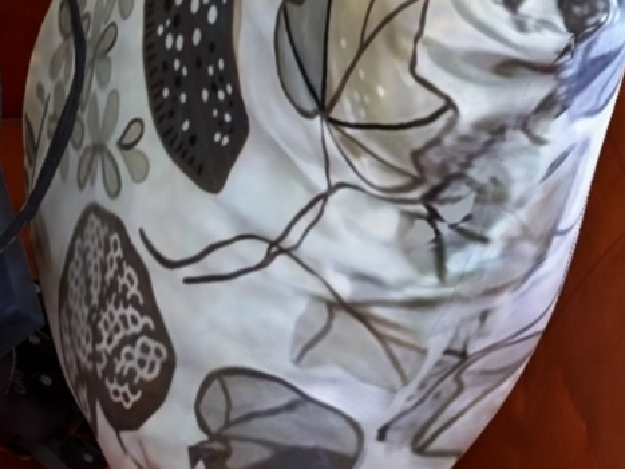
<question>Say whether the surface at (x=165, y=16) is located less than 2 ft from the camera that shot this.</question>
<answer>no</answer>
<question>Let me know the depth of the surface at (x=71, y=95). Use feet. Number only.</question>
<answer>5</answer>
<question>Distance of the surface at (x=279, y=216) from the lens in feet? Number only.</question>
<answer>4</answer>
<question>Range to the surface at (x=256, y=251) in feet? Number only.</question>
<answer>4</answer>
